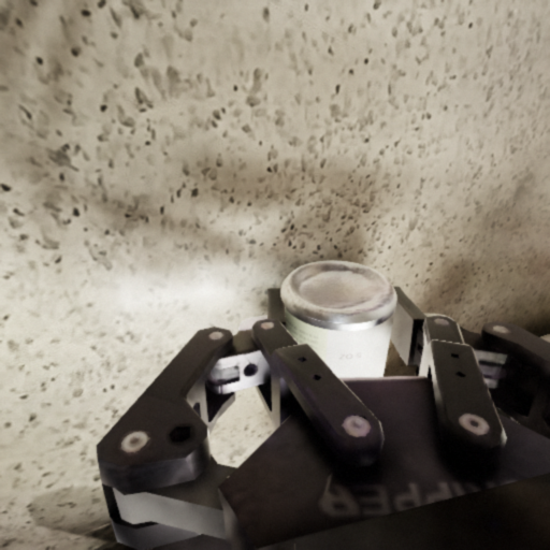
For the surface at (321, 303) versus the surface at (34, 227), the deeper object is the surface at (321, 303).
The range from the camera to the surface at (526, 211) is 9 in.
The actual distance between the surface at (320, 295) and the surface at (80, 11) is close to 5 in.
